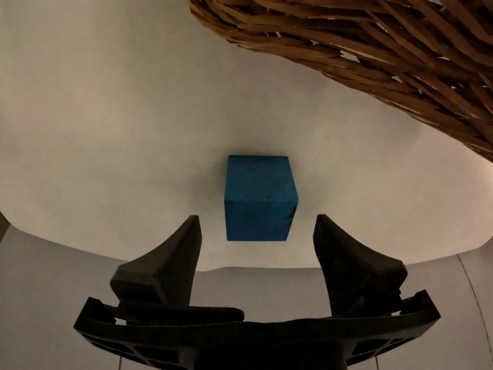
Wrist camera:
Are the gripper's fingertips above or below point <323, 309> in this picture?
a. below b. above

b

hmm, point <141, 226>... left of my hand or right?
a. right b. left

b

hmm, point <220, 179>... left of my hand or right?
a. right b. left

b

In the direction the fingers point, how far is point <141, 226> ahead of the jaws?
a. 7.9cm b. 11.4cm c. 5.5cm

a

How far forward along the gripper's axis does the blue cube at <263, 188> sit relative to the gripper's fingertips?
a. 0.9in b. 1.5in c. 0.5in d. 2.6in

c

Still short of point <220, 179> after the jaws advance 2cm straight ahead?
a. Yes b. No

a

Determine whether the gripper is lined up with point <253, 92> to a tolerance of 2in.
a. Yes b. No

b

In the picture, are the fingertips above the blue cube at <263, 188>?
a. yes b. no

b

